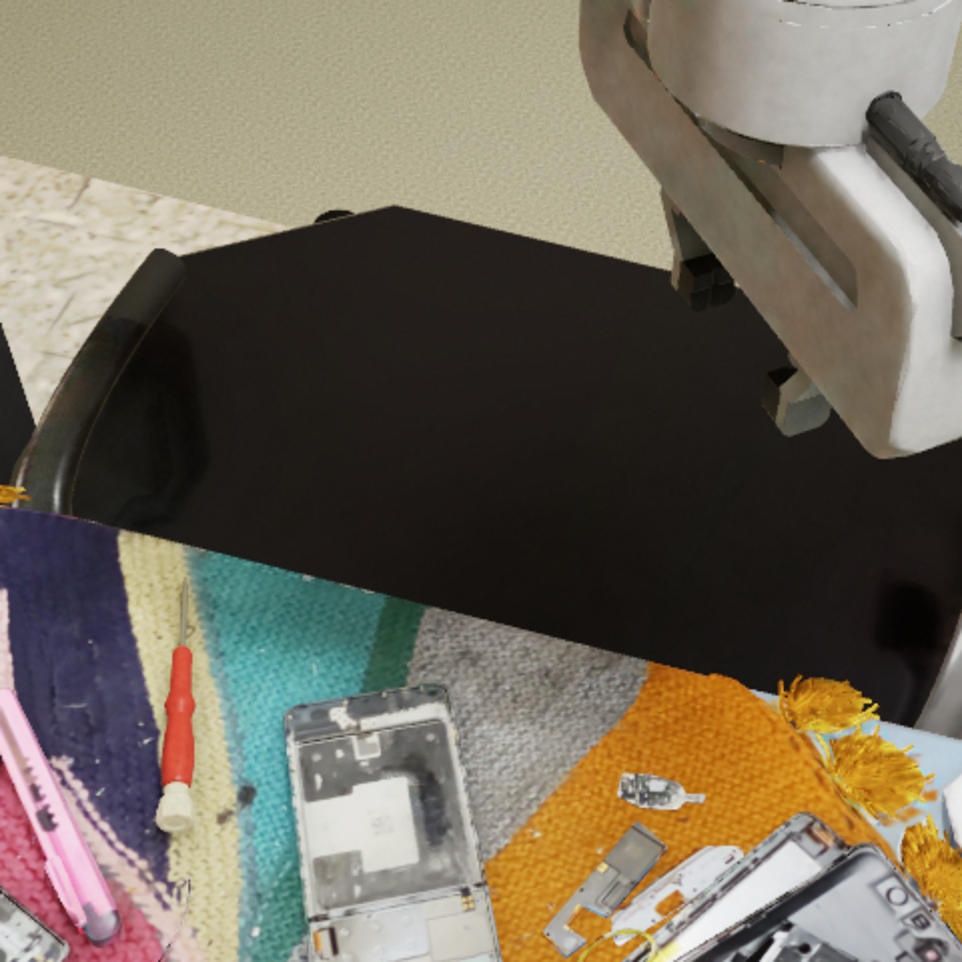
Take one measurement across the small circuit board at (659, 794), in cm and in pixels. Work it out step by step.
Physical size ≈ 3.1 cm
Edges: (619, 783), (689, 803)
Size in the image = √((689 - 619)² + (803 - 783)²) = 73 px
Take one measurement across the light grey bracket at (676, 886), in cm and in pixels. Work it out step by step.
Physical size ≈ 5.6 cm
Edges: (626, 927), (726, 846)
Size in the image = √((726 - 626)² + (927 - 846)²) = 129 px
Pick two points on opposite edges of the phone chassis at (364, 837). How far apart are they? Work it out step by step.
Physical size ≈ 7.5 cm
Edges: (296, 848), (474, 820)
Size in the image = √((474 - 296)² + (848 - 820)²) = 180 px
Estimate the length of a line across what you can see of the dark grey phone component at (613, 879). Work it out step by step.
Physical size ≈ 6.5 cm
Edges: (555, 948), (653, 833)
Size in the image = √((653 - 555)² + (948 - 833)²) = 151 px
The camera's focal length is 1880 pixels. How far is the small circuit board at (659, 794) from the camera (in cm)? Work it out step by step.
Depth = focal length × physical size / size in the image = 1880 × 3.1 / 73 = 79.8 cm
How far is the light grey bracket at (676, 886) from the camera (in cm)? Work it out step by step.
Depth = focal length × physical size / size in the image = 1880 × 5.6 / 129 = 81.6 cm
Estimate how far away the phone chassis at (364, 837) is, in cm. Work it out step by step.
Depth = focal length × physical size / size in the image = 1880 × 7.5 / 180 = 78.3 cm
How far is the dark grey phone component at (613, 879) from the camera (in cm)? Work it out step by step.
Depth = focal length × physical size / size in the image = 1880 × 6.5 / 151 = 80.9 cm
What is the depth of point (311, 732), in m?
0.823
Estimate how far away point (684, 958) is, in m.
0.747
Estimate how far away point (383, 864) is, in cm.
78.1
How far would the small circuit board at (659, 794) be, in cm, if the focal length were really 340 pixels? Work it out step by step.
Depth = focal length × physical size / size in the image = 340 × 3.1 / 73 = 14.4 cm
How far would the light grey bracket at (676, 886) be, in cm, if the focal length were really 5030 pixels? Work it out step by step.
Depth = focal length × physical size / size in the image = 5030 × 5.6 / 129 = 218.4 cm
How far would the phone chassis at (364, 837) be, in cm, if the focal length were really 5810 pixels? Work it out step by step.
Depth = focal length × physical size / size in the image = 5810 × 7.5 / 180 = 242.1 cm
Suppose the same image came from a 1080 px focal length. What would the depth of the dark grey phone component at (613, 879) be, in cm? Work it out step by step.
Depth = focal length × physical size / size in the image = 1080 × 6.5 / 151 = 46.5 cm
